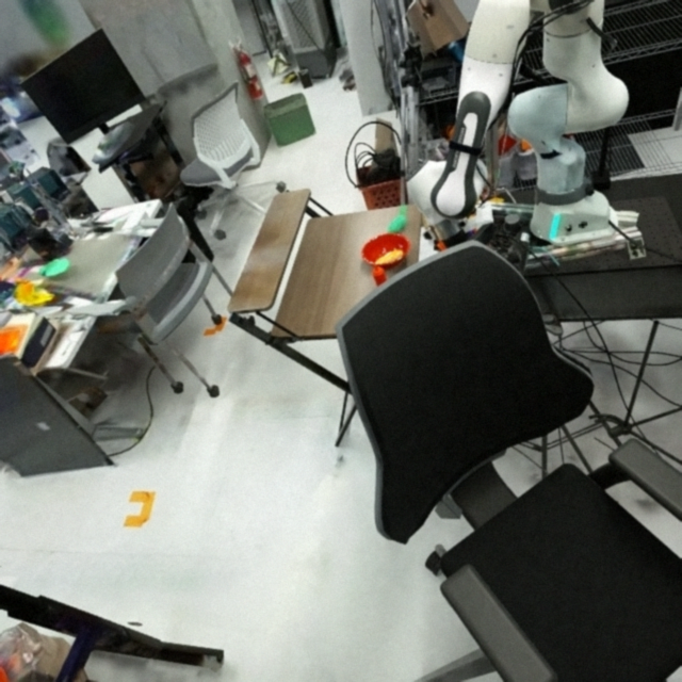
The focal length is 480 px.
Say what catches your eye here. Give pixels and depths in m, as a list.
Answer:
- office chair (571,606): 1.030 m
- cable basket (376,191): 2.878 m
- red bowl (382,246): 1.631 m

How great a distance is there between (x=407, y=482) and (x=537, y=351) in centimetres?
39.5

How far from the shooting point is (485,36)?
0.884 metres

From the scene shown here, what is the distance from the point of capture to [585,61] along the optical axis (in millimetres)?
1002

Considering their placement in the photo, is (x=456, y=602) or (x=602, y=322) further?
(x=602, y=322)

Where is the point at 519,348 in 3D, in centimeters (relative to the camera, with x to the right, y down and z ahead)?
(38.0, 1.7, 102.3)

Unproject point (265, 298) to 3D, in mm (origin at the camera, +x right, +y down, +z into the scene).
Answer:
(-223, -125, 1429)

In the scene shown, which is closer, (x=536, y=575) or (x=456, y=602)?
(x=456, y=602)

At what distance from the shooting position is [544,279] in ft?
4.389

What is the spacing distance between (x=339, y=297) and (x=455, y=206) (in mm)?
591

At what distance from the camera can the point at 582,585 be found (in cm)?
105.0

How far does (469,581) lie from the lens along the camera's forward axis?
0.931m

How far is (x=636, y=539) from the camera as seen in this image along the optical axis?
42.53 inches

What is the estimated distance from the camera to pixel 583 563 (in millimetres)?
1078

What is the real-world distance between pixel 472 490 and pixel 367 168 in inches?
88.65

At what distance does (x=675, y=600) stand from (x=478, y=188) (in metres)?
0.954

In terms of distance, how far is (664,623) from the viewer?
0.970m

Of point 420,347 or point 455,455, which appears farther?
point 455,455
